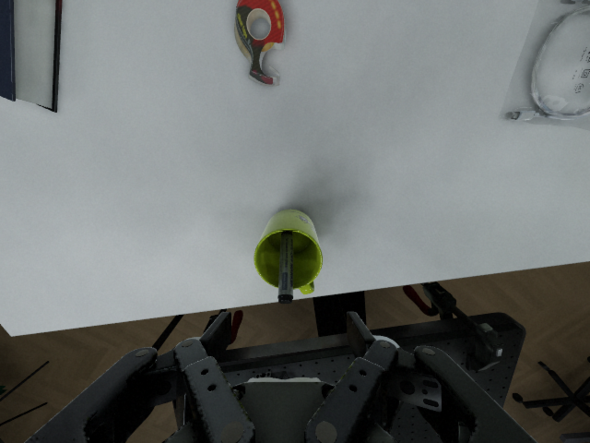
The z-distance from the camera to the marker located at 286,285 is 0.224 metres.
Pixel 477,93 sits 0.253 metres from the camera.
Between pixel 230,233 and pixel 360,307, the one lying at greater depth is pixel 360,307.
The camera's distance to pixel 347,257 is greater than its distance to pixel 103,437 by 0.268 metres.
